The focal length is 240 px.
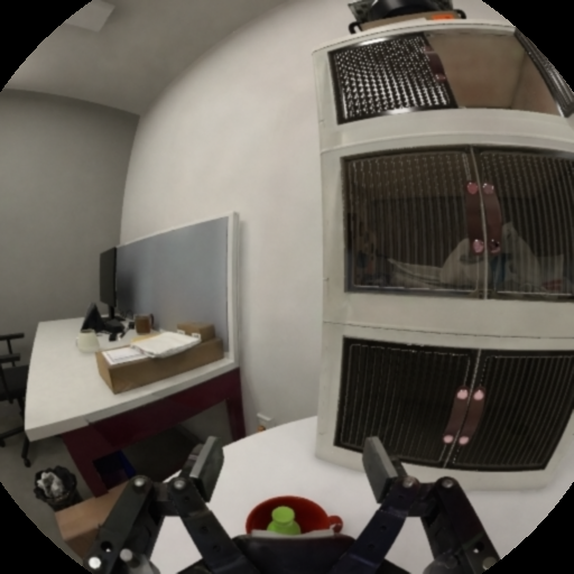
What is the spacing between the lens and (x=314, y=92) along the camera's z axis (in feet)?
2.19

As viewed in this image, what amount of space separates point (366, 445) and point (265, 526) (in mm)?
240

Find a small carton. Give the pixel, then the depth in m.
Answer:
(203,327), 0.809 m

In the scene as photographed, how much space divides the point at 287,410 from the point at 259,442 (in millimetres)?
423

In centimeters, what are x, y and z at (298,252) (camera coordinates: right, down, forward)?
(3.7, -10.8, 74.8)

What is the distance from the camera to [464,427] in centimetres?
21.9

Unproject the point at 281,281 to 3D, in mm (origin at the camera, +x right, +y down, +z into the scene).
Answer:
(-17, -17, 790)

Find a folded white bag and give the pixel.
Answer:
(174, 341)

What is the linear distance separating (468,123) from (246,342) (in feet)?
3.01

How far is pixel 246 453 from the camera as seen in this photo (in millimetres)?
377

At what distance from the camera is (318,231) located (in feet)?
2.31

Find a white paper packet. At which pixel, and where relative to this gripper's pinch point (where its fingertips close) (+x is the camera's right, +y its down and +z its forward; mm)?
(114, 359), offset (-509, 117, 426)

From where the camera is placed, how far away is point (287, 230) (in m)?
0.77

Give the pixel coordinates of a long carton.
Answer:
(174, 363)

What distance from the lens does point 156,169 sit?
1330mm

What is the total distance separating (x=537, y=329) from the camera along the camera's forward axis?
17.5 centimetres

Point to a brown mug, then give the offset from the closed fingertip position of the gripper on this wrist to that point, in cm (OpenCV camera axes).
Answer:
(145, 325), offset (-77.7, 11.5, 100.7)

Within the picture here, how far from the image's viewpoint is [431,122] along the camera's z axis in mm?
234

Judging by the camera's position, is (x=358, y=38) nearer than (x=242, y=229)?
Yes

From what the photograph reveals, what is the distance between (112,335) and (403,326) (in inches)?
51.17

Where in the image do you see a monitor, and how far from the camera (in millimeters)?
[109, 264], 1304 millimeters

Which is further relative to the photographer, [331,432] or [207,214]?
[207,214]
